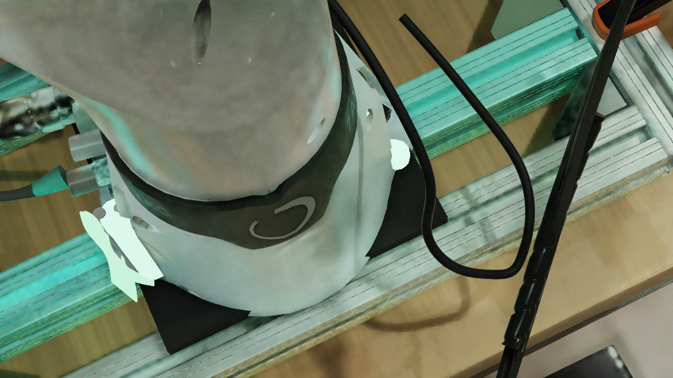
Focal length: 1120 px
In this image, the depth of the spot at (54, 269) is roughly 64.1 cm.
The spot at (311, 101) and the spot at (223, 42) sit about 5.7 cm from each other.
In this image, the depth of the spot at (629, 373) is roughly 135.1 cm.
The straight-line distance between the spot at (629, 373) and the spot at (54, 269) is 89.5 cm.
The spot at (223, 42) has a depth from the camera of 41.0 cm.
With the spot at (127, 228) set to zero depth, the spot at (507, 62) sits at 11.5 cm.
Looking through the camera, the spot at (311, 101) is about 45.5 cm away.
